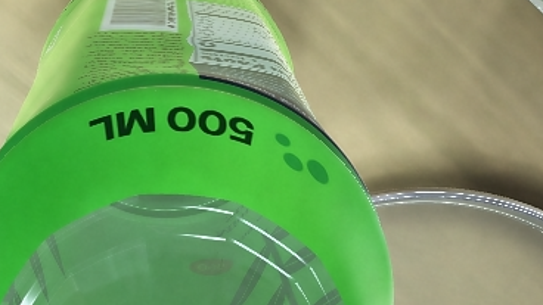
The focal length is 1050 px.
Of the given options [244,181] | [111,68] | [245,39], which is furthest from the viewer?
[245,39]

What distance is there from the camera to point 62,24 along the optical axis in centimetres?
25.5

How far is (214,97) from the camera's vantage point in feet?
0.466

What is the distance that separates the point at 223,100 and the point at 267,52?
0.046 meters

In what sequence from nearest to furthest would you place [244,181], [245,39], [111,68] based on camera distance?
1. [244,181]
2. [111,68]
3. [245,39]

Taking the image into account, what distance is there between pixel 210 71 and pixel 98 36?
3.3 centimetres

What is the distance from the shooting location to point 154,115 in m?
0.138

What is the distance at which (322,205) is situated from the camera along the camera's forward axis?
0.453 feet

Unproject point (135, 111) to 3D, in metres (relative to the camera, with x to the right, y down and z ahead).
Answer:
(-0.018, -0.006, 0.139)

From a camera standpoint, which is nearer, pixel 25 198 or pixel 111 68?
pixel 25 198

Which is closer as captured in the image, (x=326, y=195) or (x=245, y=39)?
(x=326, y=195)

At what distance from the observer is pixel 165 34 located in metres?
0.187

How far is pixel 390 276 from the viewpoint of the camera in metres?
0.152

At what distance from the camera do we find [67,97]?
0.486ft

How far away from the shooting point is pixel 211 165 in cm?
13.1

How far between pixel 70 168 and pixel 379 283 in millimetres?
46

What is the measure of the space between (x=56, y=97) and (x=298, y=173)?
3.9cm

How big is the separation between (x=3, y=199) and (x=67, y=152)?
0.037ft

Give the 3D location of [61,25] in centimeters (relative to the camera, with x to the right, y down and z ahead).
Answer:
(-5.2, -3.1, 25.6)

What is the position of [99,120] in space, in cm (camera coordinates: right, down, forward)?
(-2.3, -0.4, 13.8)

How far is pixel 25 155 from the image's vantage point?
0.140 metres

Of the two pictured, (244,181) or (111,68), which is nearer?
(244,181)
